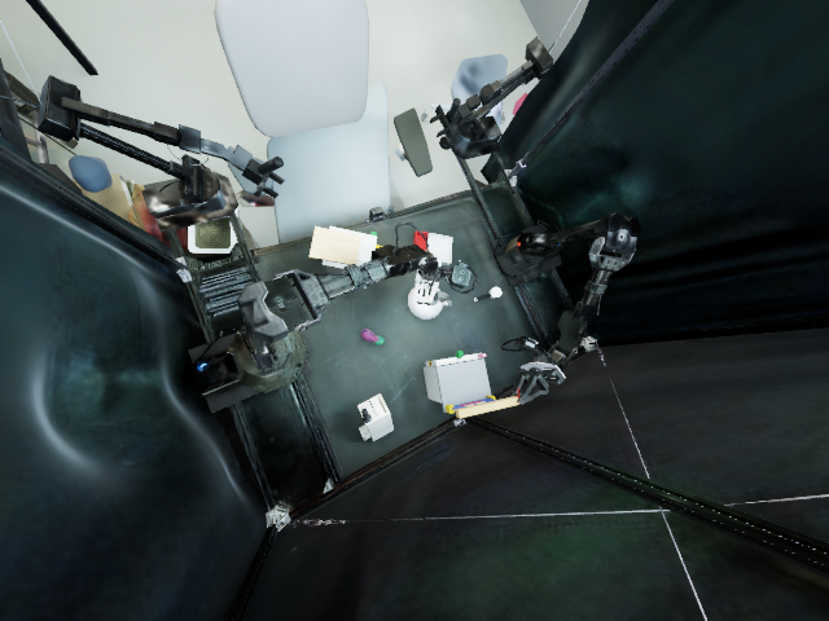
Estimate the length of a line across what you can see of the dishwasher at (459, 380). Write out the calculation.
Real size ≈ 19.8 cm
Edges: (427, 391), (487, 371)
Apparent size = √((487 − 427)² + (391 − 371)²) = 63 px
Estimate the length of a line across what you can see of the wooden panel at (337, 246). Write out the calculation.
Real size ≈ 12.3 cm
Edges: (312, 241), (357, 250)
Apparent size = √((357 − 312)² + (250 − 241)²) = 46 px
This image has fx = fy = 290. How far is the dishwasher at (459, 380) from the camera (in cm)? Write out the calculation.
Distance = focal length × real size / apparent size = 290 × 19.8 / 63 = 91.1 cm
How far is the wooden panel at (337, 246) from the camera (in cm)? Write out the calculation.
Distance = focal length × real size / apparent size = 290 × 12.3 / 46 = 77.5 cm
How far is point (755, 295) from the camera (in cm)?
66.7
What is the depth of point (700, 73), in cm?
62.1
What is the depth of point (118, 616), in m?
0.308
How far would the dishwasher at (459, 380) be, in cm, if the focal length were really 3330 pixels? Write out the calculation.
Distance = focal length × real size / apparent size = 3330 × 19.8 / 63 = 1046.6 cm
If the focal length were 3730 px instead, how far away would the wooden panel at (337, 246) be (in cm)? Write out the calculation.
Distance = focal length × real size / apparent size = 3730 × 12.3 / 46 = 997.4 cm
